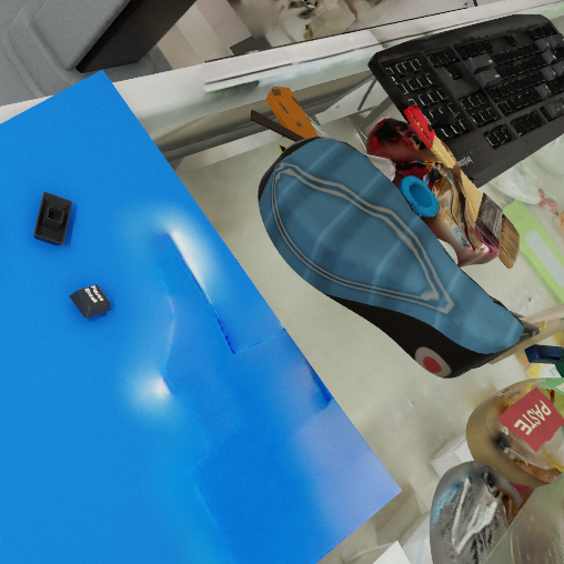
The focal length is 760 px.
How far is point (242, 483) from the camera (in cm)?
43.3
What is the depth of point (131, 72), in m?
1.478
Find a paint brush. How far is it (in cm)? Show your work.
Position in the image: (494, 219)
Edge pixels: (460, 173), (517, 258)
Span in pixels = √((517 - 460)² + (258 - 173)²) = 102 px
Actual span ≈ 9.7 cm
Depth = focal length × actual span / span in pixels = 760 × 9.7 / 102 = 72.3 cm
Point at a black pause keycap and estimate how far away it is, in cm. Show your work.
Position in the image: (94, 299)
Edge pixels: (82, 288), (100, 314)
Span in pixels = √((100 - 82)² + (314 - 288)²) = 32 px
Actual span ≈ 1.7 cm
Depth = focal length × actual span / span in pixels = 760 × 1.7 / 32 = 40.4 cm
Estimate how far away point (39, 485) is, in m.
0.370
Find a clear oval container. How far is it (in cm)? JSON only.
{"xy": [475, 503], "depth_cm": 50.9}
